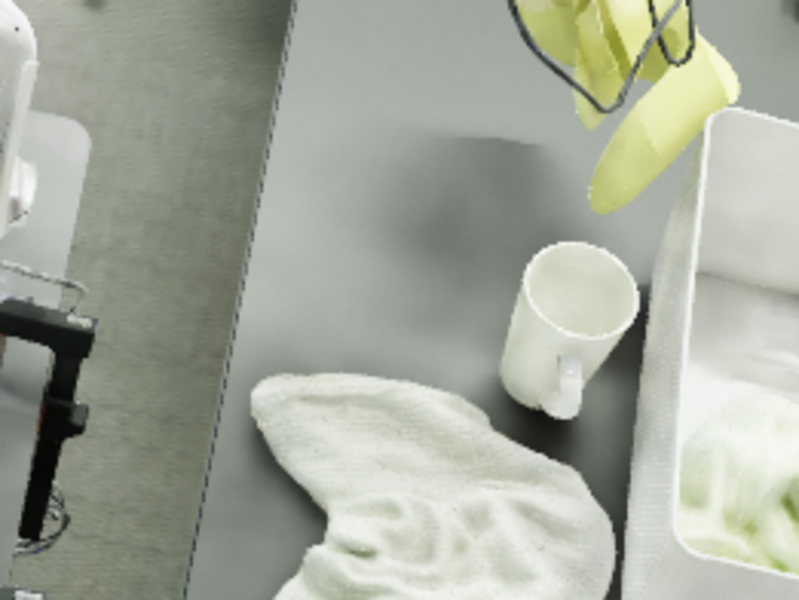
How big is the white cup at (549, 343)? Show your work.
Physical span: about 12.4 cm
Endpoints: (516, 397), (606, 251)
Span in pixels = sqrt((606 - 516)^2 + (397 - 251)^2) = 172 px
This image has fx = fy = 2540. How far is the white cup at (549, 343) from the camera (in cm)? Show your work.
Depth = focal length * physical span / span in pixels = 2540 * 12.4 / 172 = 183.1 cm
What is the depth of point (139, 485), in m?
2.626
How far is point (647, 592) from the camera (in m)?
1.669
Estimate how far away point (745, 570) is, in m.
1.601
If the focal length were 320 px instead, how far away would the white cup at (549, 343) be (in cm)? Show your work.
Depth = focal length * physical span / span in pixels = 320 * 12.4 / 172 = 23.1 cm
